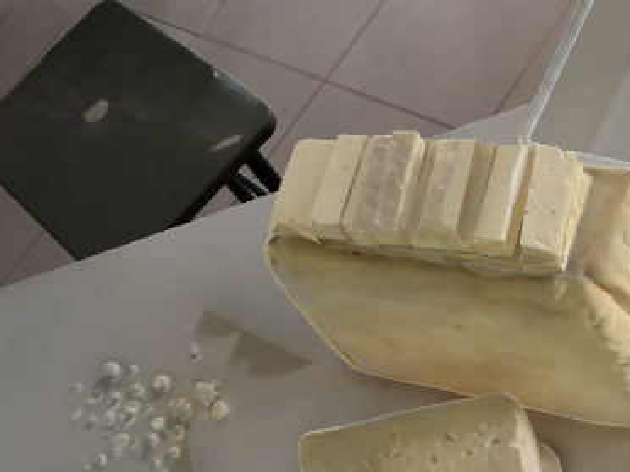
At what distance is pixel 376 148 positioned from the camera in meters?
0.45

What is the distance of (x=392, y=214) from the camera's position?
433 millimetres

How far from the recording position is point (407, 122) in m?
1.67

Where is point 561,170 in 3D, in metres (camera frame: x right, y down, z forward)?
(0.103, -0.028, 0.429)

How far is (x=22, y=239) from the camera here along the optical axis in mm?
1868

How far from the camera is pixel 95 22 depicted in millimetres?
1359

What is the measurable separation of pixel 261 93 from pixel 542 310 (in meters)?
1.43

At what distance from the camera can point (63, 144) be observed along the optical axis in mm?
1265

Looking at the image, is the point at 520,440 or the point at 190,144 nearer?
the point at 520,440

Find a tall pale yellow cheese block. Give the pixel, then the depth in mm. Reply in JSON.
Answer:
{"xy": [620, 337], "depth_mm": 426}

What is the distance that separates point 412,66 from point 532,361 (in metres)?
1.30

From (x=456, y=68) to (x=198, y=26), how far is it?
21.65 inches

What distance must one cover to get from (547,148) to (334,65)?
1.39 metres

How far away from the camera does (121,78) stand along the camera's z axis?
4.216 ft

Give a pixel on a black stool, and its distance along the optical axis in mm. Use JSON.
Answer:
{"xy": [109, 142], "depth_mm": 1236}

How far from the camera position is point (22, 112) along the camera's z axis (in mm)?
1324

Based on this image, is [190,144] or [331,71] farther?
[331,71]

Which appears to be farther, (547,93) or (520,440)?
(547,93)

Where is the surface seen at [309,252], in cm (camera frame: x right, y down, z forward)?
(-0.3, 0.8, 48.0)
